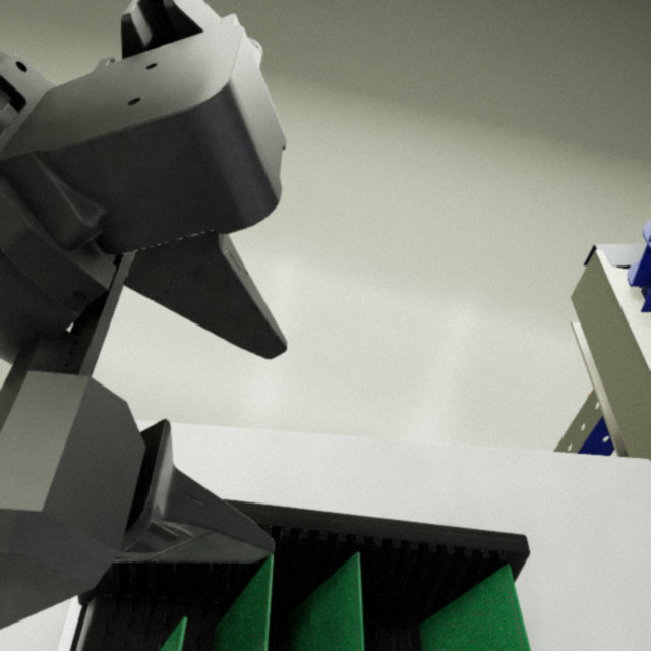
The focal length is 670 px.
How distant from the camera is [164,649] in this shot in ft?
1.113

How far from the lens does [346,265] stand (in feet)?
6.779

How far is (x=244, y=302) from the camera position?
0.262 meters

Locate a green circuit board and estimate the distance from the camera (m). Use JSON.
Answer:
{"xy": [178, 634], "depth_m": 0.325}

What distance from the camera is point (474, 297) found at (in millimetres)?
2041

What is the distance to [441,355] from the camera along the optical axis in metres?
1.844

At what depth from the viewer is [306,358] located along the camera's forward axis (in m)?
1.768

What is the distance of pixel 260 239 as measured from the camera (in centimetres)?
210.3

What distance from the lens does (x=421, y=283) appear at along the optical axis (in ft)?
6.744

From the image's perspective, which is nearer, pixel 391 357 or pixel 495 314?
pixel 391 357

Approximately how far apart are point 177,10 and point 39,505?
123 millimetres

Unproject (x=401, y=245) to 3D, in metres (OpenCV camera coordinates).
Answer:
(0.245, -0.259, 2.179)

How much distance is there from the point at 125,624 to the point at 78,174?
328 millimetres

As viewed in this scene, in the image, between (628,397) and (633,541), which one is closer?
(633,541)

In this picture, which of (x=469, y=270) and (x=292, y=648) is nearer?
(x=292, y=648)

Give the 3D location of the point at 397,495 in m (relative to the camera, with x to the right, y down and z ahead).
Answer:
(0.054, 0.127, 0.503)

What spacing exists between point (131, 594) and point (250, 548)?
0.237 m

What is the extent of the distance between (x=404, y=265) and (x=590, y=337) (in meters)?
1.417
